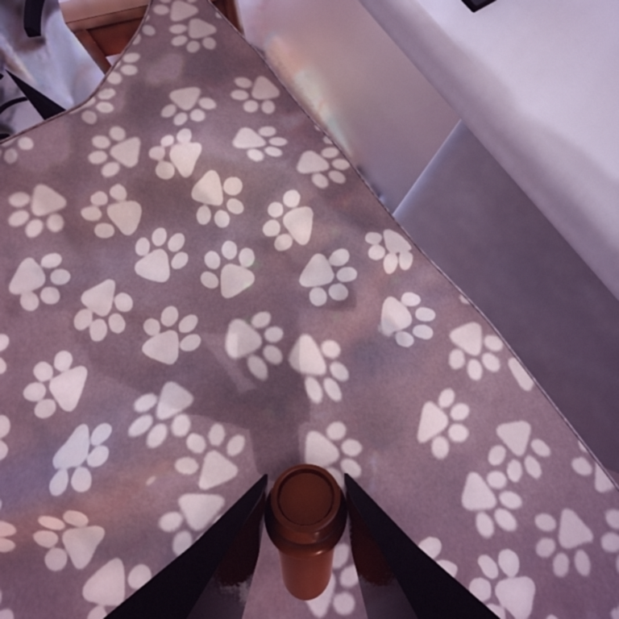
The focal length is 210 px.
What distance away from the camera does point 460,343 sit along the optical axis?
117 millimetres

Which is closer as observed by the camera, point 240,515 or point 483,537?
point 240,515

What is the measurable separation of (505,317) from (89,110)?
0.44 meters

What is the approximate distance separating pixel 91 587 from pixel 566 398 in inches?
17.95

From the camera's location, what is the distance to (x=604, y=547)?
0.347ft

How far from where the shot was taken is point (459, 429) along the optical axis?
0.367 ft

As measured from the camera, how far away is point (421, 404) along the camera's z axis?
111 millimetres

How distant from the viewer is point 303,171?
0.412ft

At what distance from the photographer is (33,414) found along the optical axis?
0.354ft

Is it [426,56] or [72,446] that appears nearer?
[72,446]

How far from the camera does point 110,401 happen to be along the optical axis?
10.8cm

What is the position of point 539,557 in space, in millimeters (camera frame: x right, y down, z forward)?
(113, 122, 104)

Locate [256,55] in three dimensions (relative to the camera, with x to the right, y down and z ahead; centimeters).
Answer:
(-3.6, -17.2, 14.4)

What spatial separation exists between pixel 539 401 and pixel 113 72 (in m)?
0.32

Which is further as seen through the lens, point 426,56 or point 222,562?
point 426,56

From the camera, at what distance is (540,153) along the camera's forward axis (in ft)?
0.39

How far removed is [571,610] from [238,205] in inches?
10.48
